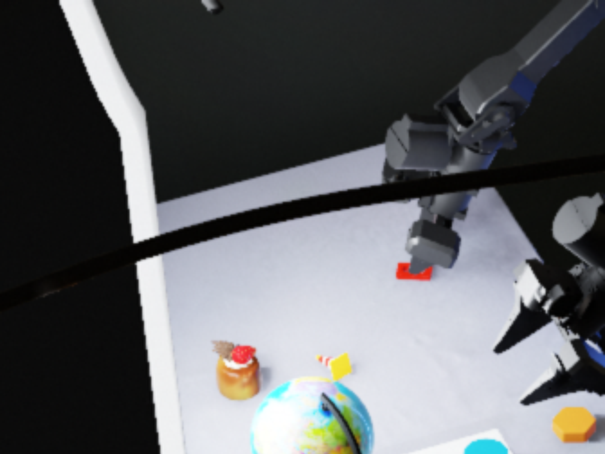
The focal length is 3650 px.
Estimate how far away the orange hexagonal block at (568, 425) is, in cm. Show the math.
Physical span ≈ 4.9 cm
Edges: (553, 425), (595, 425)
Span in pixels = 595 − 553 = 42 px
Distance = focal length × physical span / span in pixels = 3650 × 4.9 / 42 = 425.8 cm
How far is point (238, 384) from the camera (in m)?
4.338
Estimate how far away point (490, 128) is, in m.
4.294
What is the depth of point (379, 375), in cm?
436.9
